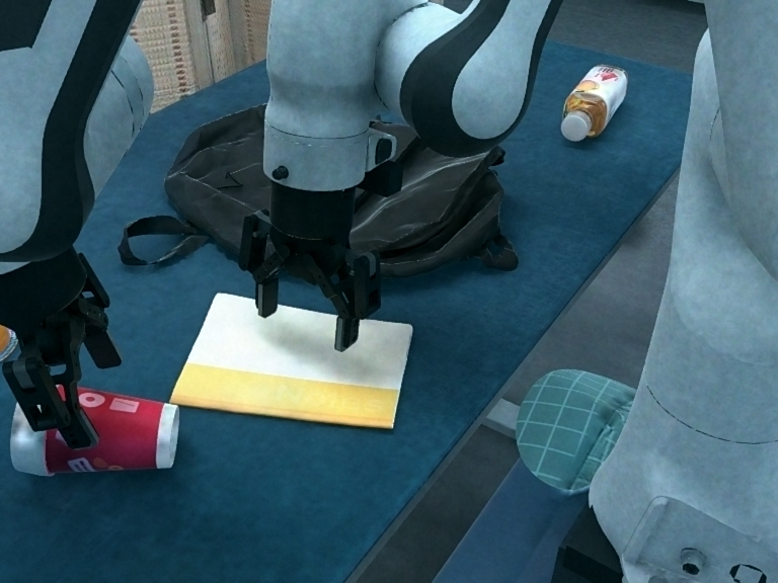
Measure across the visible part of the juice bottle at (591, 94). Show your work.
True span ≈ 6.9 cm
Endpoints: (577, 85), (614, 110)
Apparent span = √((614 - 577)² + (110 - 85)²) = 45 px
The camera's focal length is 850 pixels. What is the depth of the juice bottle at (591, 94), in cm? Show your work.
Depth = focal length × true span / apparent span = 850 × 6.9 / 45 = 130.3 cm
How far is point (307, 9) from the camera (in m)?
0.64
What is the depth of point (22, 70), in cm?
38.7
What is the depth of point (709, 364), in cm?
52.2
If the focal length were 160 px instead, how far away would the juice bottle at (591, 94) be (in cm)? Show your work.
Depth = focal length × true span / apparent span = 160 × 6.9 / 45 = 24.5 cm
